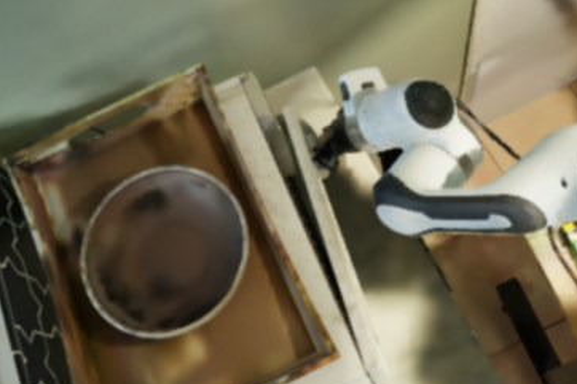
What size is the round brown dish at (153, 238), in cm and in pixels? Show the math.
Actual span ≈ 25.1 cm
Edge pixels: (164, 166), (164, 337)
Span in pixels = 337 − 166 = 171 px
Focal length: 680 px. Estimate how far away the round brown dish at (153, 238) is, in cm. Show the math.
Depth = focal length × actual span / span in pixels = 680 × 25.1 / 171 = 99.8 cm
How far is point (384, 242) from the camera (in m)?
1.283
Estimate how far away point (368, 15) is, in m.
1.397
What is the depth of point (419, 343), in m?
1.197
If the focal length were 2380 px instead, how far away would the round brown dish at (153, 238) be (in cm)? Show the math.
Depth = focal length × actual span / span in pixels = 2380 × 25.1 / 171 = 349.3 cm
